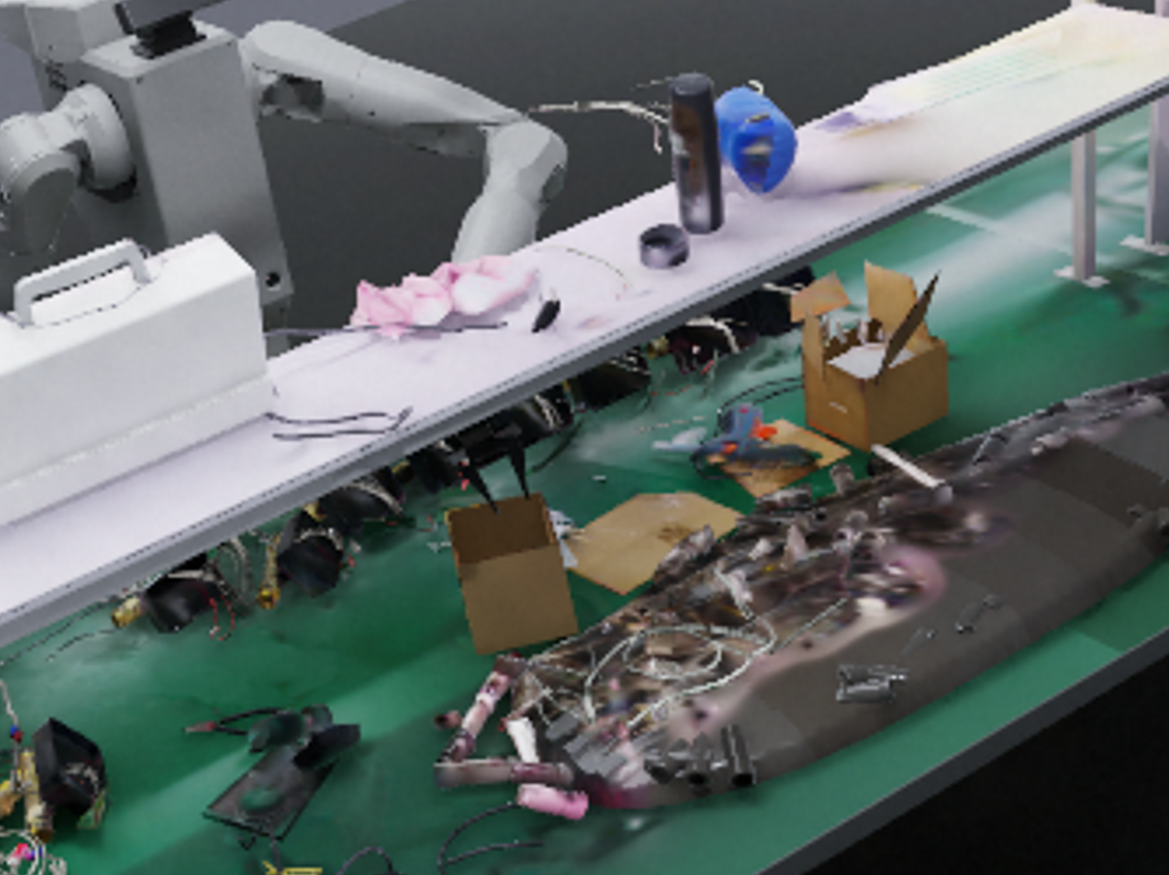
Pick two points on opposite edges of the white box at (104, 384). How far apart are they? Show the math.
Physical size ≈ 27.5 cm
Edge pixels: (54, 266), (142, 472)
Size in the image = sqrt((142 - 54)^2 + (472 - 266)^2) = 224 px
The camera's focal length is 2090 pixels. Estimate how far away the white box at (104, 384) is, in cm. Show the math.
Distance from the camera = focal length * physical size / size in the image = 2090 * 27.5 / 224 = 256.6 cm
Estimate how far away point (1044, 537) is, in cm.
272.8
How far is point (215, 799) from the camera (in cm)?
269.3
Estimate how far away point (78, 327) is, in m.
2.38
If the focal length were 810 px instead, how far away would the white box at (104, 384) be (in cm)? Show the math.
Distance from the camera = focal length * physical size / size in the image = 810 * 27.5 / 224 = 99.4 cm
